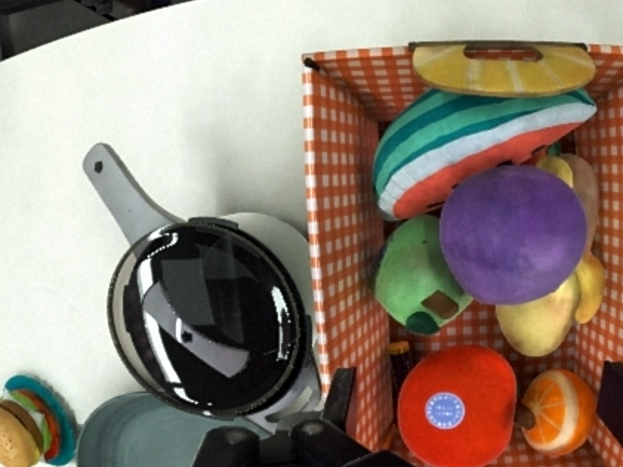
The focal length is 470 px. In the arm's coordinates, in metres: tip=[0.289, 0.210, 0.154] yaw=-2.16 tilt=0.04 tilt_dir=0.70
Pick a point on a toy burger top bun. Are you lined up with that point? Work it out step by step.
Toy burger top bun: pixel (21, 457)
Where the gripper would land: (457, 309)
Error right in the picture ~ -0.358 m
Error up in the picture ~ -0.164 m
Picture right, in the arm's axes = (cos(yaw), sin(yaw)) = (cos(-2.16), sin(-2.16)) = (-0.556, -0.831)
Picture up, in the arm's axes = (-sin(yaw), cos(yaw)) = (0.831, -0.556)
Move = error right * picture right + error up * picture up = -0.358 * (-0.556, -0.831) + (-0.164) * (0.831, -0.556) = (0.063, 0.389) m
Goal = tip + move = (0.289, 0.210) + (0.063, 0.389) = (0.352, 0.599) m
Length of the move = sqrt(0.063**2 + 0.389**2) = 0.394 m
Lined up (within 0.02 m)? 0.394 >= 0.02, so no
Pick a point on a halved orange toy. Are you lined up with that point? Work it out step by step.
Halved orange toy: pixel (552, 411)
Where the gripper would land: (457, 309)
Error right in the picture ~ 0.065 m
Error up in the picture ~ -0.070 m
Picture right, in the arm's axes = (cos(yaw), sin(yaw)) = (cos(-2.16), sin(-2.16)) = (-0.556, -0.831)
Picture up, in the arm's axes = (-sin(yaw), cos(yaw)) = (0.831, -0.556)
Move = error right * picture right + error up * picture up = 0.065 * (-0.556, -0.831) + (-0.070) * (0.831, -0.556) = (-0.094, -0.015) m
Goal = tip + move = (0.289, 0.210) + (-0.094, -0.015) = (0.195, 0.195) m
Length of the move = sqrt((-0.094)**2 + (-0.015)**2) = 0.095 m
Lined up (within 0.02 m)? 0.095 >= 0.02, so no
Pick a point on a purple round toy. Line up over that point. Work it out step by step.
Purple round toy: pixel (496, 213)
Where the gripper would land: (457, 309)
Error right in the picture ~ 0.009 m
Error up in the picture ~ 0.057 m
Picture right, in the arm's axes = (cos(yaw), sin(yaw)) = (cos(-2.16), sin(-2.16)) = (-0.556, -0.831)
Picture up, in the arm's axes = (-sin(yaw), cos(yaw)) = (0.831, -0.556)
Move = error right * picture right + error up * picture up = 0.009 * (-0.556, -0.831) + 0.057 * (0.831, -0.556) = (0.042, -0.039) m
Goal = tip + move = (0.289, 0.210) + (0.042, -0.039) = (0.331, 0.171) m
Length of the move = sqrt(0.042**2 + (-0.039)**2) = 0.057 m
Lined up before moving (within 0.02 m)? 0.057 >= 0.02, so no
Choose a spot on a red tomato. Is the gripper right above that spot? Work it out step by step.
Red tomato: pixel (472, 426)
Where the gripper would land: (457, 309)
Error right in the picture ~ 0.010 m
Error up in the picture ~ -0.060 m
Picture right, in the arm's axes = (cos(yaw), sin(yaw)) = (cos(-2.16), sin(-2.16)) = (-0.556, -0.831)
Picture up, in the arm's axes = (-sin(yaw), cos(yaw)) = (0.831, -0.556)
Move = error right * picture right + error up * picture up = 0.010 * (-0.556, -0.831) + (-0.060) * (0.831, -0.556) = (-0.055, 0.025) m
Goal = tip + move = (0.289, 0.210) + (-0.055, 0.025) = (0.234, 0.235) m
Length of the move = sqrt((-0.055)**2 + 0.025**2) = 0.060 m
Lined up (within 0.02 m)? 0.060 >= 0.02, so no
